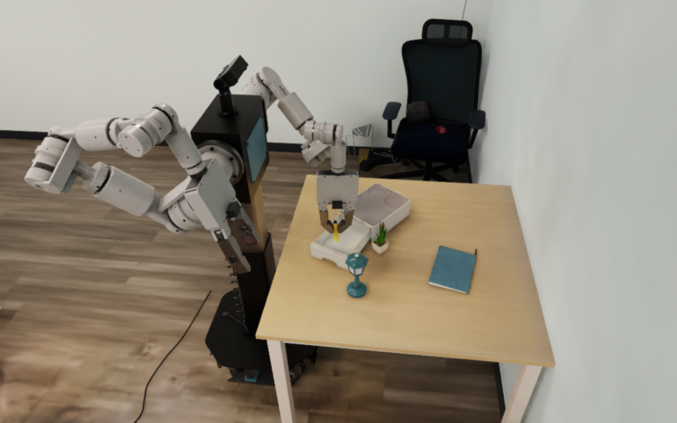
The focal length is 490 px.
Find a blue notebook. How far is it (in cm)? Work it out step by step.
Position in the image: (457, 276)
Edge pixels: (434, 263), (472, 272)
Size in the image = √((472 - 434)² + (272 - 263)²) = 39 px
Real size ≈ 15.0 cm
Distance from the camera = focal length · real size / size in the image = 490 · 15.0 / 39 = 188.5 cm
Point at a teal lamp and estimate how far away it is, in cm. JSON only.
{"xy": [353, 289], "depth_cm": 185.1}
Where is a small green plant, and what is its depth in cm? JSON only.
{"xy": [381, 245], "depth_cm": 201.0}
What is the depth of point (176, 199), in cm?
136.6
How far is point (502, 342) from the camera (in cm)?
167.7
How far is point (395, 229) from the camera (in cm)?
215.2
